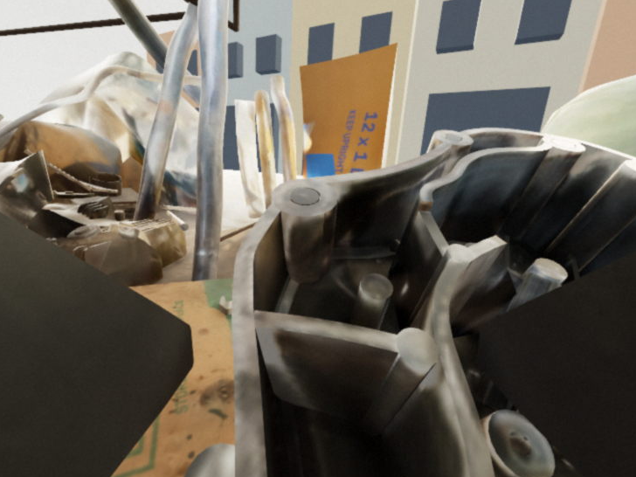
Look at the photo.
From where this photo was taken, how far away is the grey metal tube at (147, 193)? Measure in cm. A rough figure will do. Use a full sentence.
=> From the viewpoint of this photo, the grey metal tube at (147, 193) is 72 cm away.
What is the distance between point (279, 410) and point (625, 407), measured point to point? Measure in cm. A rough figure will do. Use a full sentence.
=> Point (625, 407) lies at a distance from point (279, 410) of about 8 cm.
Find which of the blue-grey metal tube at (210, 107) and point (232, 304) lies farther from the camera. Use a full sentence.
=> Of the blue-grey metal tube at (210, 107) and point (232, 304), the one with the larger depth is the blue-grey metal tube at (210, 107).
